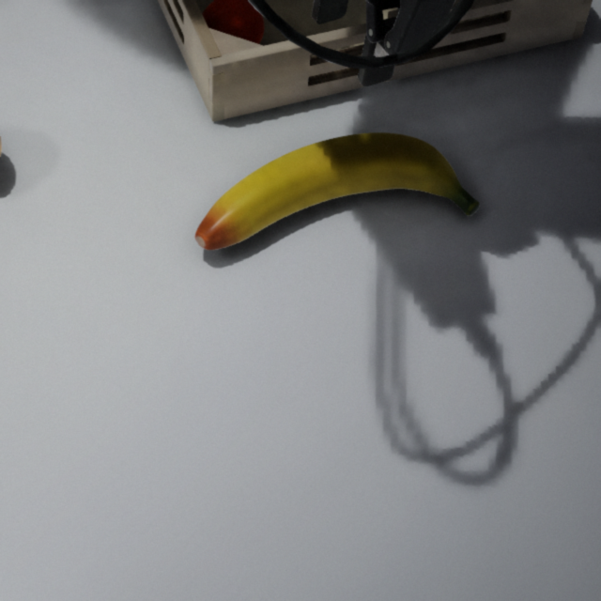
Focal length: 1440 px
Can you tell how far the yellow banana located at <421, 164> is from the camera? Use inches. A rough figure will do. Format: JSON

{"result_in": 36}

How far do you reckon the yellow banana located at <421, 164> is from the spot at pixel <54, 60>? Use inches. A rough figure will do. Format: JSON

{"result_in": 11}

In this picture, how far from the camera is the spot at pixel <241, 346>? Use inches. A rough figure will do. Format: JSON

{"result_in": 34}

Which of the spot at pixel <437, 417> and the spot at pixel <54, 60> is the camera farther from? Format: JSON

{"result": "spot at pixel <54, 60>"}

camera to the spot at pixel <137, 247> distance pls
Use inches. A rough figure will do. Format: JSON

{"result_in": 35}

